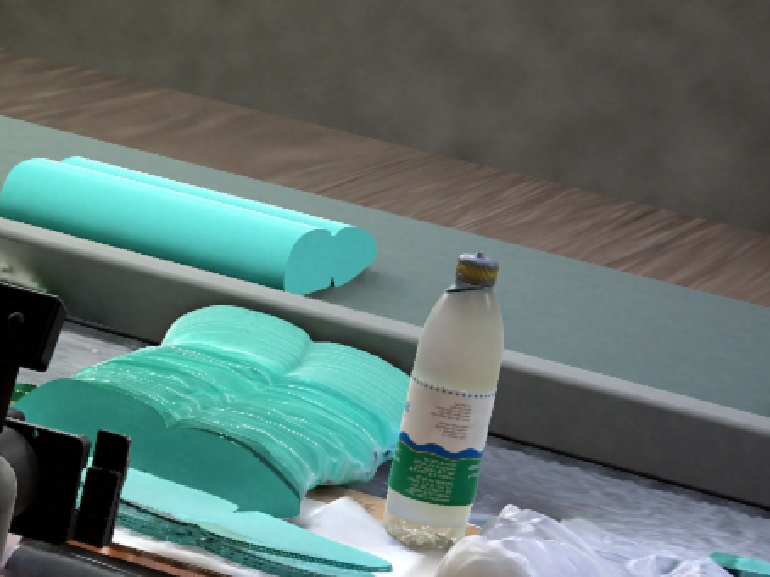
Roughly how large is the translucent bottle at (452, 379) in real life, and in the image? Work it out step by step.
True size ~ 20.0 cm
Opposite edges: (420, 546), (471, 284)
Size in pixels = sqrt((471 - 420)**2 + (546 - 284)**2) = 267 px
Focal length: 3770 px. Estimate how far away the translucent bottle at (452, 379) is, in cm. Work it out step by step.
Distance from the camera = focal length * true size / size in pixels = 3770 * 20.0 / 267 = 282.4 cm
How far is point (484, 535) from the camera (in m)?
2.753
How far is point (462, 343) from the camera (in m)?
2.773
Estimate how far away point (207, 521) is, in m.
2.731
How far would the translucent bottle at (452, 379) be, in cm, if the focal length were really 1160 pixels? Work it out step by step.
Distance from the camera = focal length * true size / size in pixels = 1160 * 20.0 / 267 = 86.9 cm
